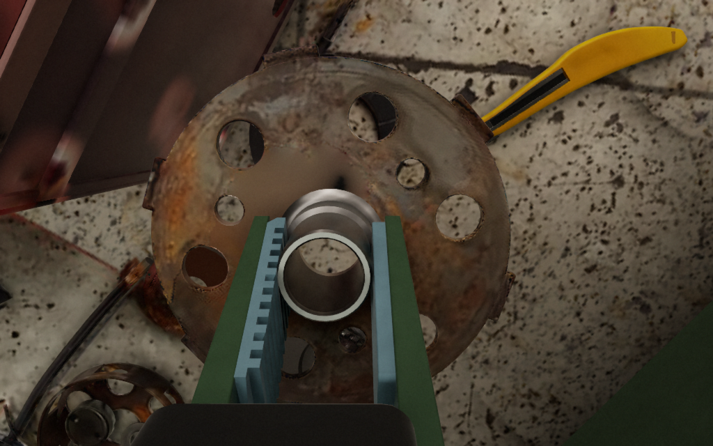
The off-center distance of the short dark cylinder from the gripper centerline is 19.1 cm to the left.
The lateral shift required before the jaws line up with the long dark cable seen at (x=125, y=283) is 15.5 cm to the left.
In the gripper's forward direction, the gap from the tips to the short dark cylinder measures 13.9 cm.
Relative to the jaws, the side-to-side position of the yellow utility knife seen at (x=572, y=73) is 15.0 cm to the right.
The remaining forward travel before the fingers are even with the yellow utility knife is 25.7 cm.
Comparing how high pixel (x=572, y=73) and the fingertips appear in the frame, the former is higher.
